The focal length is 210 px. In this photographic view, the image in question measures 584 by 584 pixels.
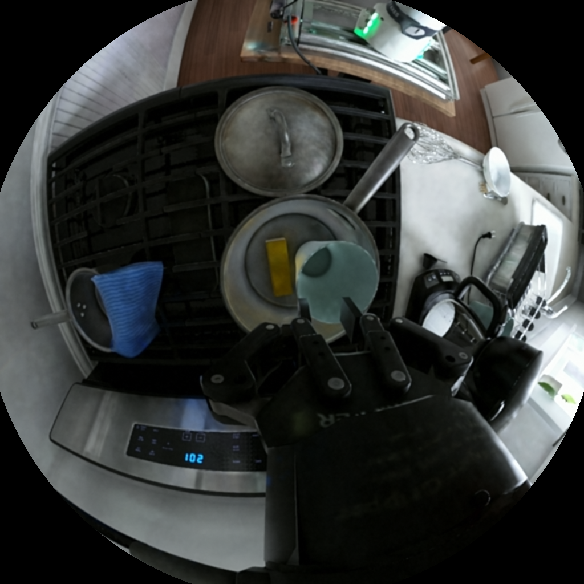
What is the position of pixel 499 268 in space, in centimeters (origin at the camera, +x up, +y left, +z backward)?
(6.3, -56.5, -37.9)

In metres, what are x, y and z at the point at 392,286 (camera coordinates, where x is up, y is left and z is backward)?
(0.011, -0.188, -0.370)

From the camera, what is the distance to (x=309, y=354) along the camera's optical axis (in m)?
0.088

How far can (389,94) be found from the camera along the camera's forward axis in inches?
9.35

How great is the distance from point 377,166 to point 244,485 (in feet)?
1.426

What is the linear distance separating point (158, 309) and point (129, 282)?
6.74 inches

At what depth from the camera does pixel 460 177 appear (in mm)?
335

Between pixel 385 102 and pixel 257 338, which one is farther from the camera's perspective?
pixel 385 102

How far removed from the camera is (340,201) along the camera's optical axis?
1.211 ft

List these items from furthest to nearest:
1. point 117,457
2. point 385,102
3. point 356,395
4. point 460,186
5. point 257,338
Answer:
point 460,186 → point 385,102 → point 117,457 → point 257,338 → point 356,395

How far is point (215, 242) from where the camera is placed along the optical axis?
1.210 ft

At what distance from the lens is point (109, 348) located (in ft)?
0.873

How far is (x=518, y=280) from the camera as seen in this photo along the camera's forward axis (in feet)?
1.007

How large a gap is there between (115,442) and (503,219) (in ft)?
3.505

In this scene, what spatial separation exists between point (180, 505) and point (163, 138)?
70.5cm

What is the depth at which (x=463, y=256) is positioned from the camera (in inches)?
16.08

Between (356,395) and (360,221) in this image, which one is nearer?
(356,395)

